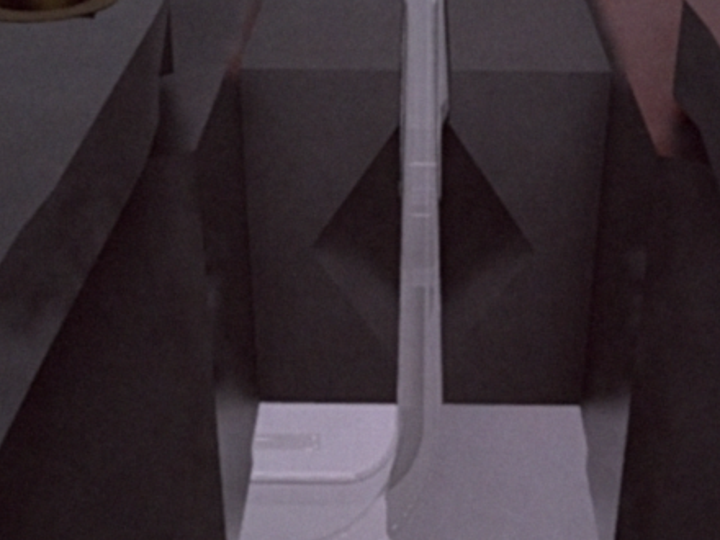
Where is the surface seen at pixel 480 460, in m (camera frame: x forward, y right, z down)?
(0.174, 0.017, 0.026)

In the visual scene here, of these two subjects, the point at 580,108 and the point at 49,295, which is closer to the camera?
the point at 49,295

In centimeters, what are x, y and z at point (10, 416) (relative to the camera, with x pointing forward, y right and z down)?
(3.2, -0.9, 0.4)

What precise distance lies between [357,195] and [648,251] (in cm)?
2.9

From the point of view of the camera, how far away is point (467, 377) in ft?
0.220

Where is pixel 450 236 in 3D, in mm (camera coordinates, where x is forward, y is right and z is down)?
(77, 6, -2)

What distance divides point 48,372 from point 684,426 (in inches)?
1.03

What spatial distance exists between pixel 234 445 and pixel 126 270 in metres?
0.013

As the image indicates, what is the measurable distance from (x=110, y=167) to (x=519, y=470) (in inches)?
5.52

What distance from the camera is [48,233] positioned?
0.034 metres

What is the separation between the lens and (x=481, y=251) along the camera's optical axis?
0.070m

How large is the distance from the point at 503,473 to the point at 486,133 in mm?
120

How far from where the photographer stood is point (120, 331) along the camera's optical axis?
0.050 m

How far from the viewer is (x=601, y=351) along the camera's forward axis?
0.198ft

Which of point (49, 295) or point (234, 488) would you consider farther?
point (234, 488)

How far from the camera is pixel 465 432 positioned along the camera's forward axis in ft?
0.572

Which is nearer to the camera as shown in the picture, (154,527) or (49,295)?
(49,295)

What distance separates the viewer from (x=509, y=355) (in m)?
0.066

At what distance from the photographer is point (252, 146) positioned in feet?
0.199

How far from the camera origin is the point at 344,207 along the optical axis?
72 millimetres
